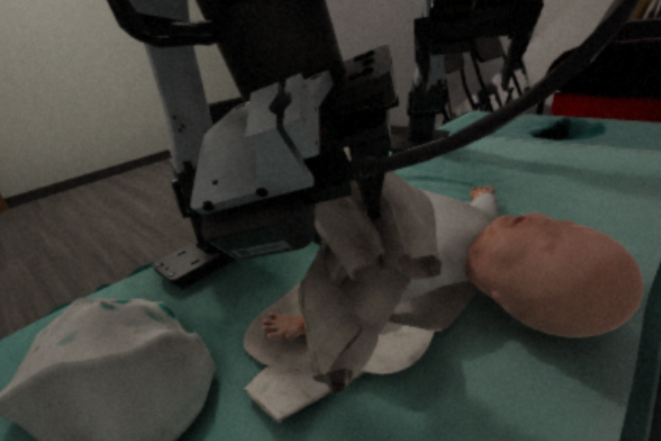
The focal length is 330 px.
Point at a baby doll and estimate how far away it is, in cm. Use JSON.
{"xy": [574, 299], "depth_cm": 28.9}
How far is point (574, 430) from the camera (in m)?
0.270
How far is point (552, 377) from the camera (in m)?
0.310
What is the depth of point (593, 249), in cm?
28.6
